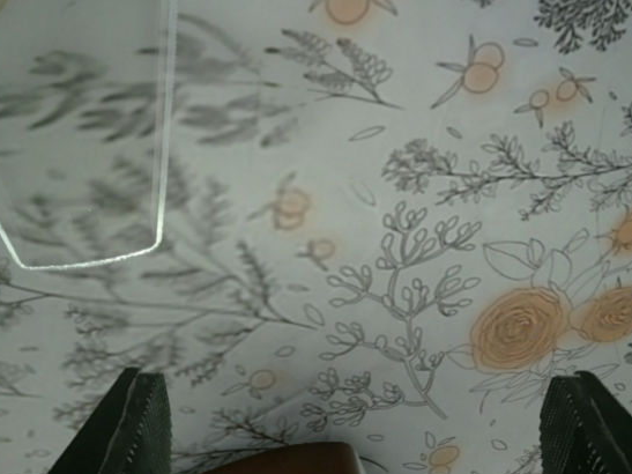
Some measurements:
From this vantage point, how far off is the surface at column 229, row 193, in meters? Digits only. 0.222
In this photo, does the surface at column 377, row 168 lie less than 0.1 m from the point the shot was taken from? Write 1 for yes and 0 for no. 0
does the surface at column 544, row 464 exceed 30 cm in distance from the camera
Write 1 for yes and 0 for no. 0
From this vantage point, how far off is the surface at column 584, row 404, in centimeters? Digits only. 10.2
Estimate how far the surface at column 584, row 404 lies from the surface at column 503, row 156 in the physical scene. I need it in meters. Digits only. 0.147
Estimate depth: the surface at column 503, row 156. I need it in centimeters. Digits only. 23.9
